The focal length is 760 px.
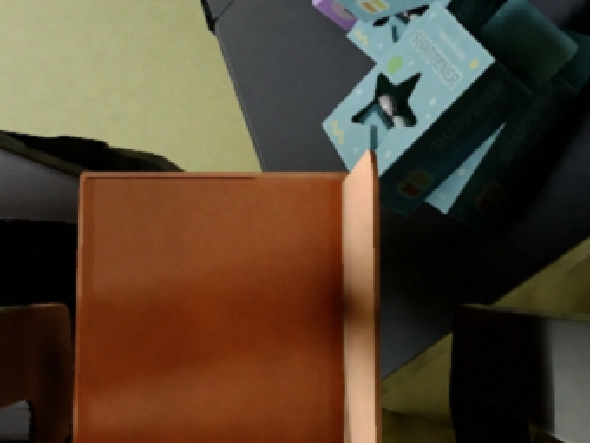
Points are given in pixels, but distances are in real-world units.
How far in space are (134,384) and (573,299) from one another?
160mm

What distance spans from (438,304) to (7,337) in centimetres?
29.0

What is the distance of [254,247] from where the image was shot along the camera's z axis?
3.47 inches

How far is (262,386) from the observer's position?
0.087m

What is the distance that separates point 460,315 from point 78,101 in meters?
1.811

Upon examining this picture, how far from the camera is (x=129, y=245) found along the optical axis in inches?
3.44

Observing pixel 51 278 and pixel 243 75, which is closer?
pixel 51 278

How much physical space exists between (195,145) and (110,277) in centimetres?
193.2

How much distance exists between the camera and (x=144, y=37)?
1716 mm

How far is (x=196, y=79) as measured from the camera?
1.838 metres

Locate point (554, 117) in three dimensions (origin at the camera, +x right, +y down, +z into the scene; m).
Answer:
(0.114, -0.046, 0.330)

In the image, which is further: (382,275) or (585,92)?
(382,275)

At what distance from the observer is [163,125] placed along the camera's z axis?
75.52 inches

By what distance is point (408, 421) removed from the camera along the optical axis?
251mm

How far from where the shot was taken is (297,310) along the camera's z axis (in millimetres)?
88

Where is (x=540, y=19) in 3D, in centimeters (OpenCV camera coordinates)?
(10.5, -8.6, 32.0)

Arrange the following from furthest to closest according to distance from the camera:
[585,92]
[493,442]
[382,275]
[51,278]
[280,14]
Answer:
1. [280,14]
2. [382,275]
3. [585,92]
4. [51,278]
5. [493,442]

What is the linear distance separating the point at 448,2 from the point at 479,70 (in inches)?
3.32

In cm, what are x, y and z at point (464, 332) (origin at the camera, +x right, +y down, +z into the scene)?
(2.0, 1.3, 9.1)

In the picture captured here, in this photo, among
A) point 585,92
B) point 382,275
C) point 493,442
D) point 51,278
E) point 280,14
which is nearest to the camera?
point 493,442

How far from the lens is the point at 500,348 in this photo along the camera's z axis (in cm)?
7.6
